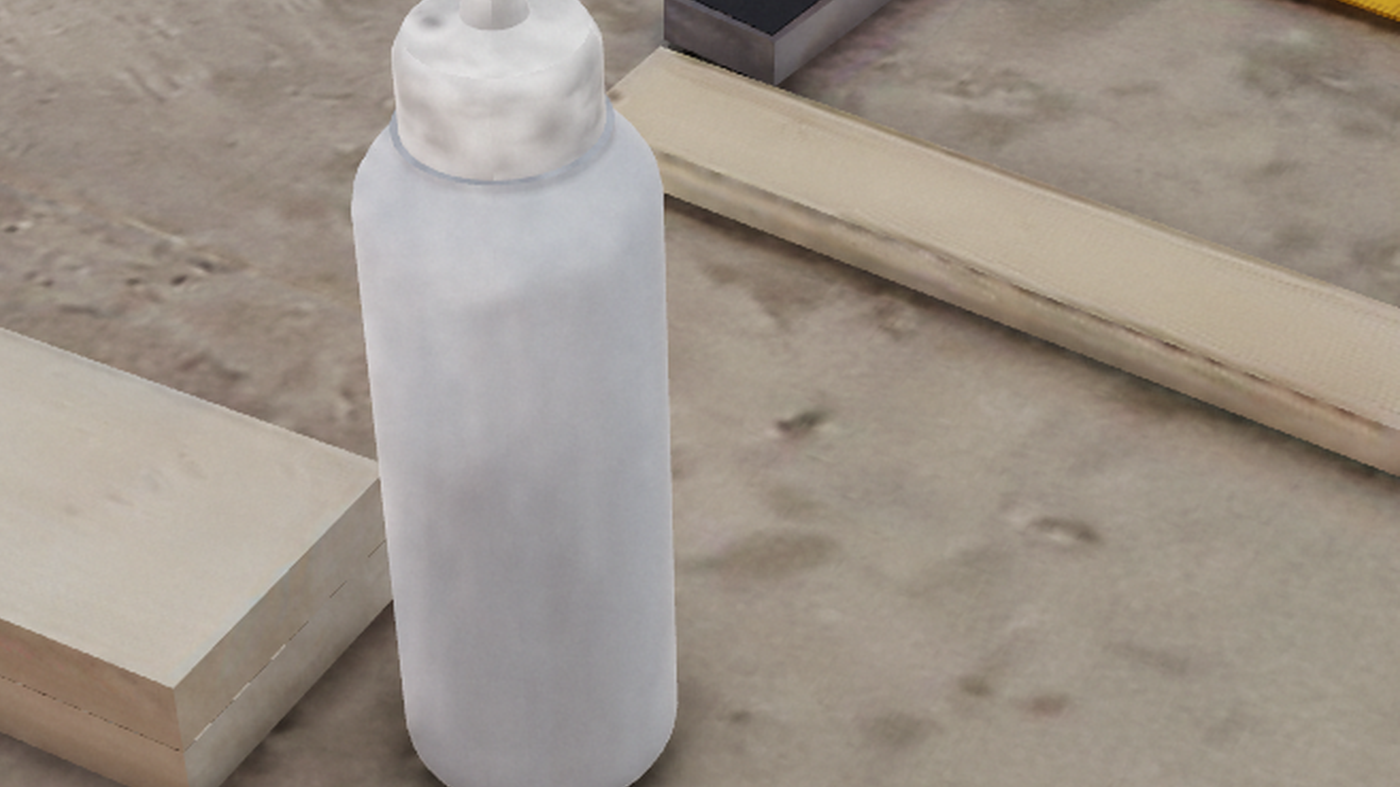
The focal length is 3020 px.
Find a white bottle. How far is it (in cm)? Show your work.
Pixel: (571, 560)
Edge pixels: (379, 469), (670, 445)
Apparent size = sqrt((670 - 379)**2 + (469 - 445)**2) = 292 px
Physical size ~ 5.4 cm
Depth = focal length * physical size / apparent size = 3020 * 5.4 / 292 = 55.8 cm
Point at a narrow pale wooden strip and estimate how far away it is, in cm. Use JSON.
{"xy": [1347, 375], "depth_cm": 67.5}
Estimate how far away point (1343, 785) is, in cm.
59.7
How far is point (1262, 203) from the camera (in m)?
0.75
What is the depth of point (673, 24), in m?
0.81
